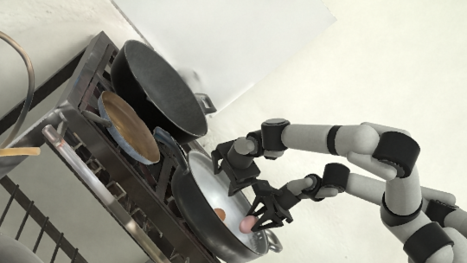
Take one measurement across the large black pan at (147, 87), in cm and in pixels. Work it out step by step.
True size ≈ 32.1 cm
Edges: (114, 59), (204, 135)
Size in the image = √((204 − 114)² + (135 − 59)²) = 118 px
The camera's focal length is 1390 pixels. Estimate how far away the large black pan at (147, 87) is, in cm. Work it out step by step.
Distance = focal length × true size / size in the image = 1390 × 32.1 / 118 = 378.1 cm
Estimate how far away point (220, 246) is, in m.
3.419
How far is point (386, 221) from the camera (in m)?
3.054
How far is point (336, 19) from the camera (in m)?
3.850
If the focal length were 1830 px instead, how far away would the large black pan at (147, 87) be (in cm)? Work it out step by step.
Distance = focal length × true size / size in the image = 1830 × 32.1 / 118 = 497.8 cm
